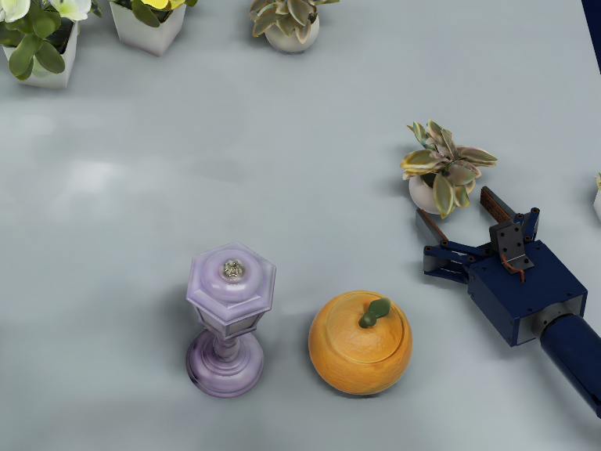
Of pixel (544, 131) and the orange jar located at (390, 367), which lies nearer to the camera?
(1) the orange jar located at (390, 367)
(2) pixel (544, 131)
1
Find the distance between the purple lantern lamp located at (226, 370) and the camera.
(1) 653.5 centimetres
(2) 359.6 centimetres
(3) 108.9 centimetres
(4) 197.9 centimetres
3
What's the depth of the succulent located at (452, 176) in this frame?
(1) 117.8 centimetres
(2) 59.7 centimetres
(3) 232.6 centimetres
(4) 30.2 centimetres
1
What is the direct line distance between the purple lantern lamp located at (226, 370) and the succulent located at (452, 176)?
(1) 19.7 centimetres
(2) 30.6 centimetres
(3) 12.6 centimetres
2
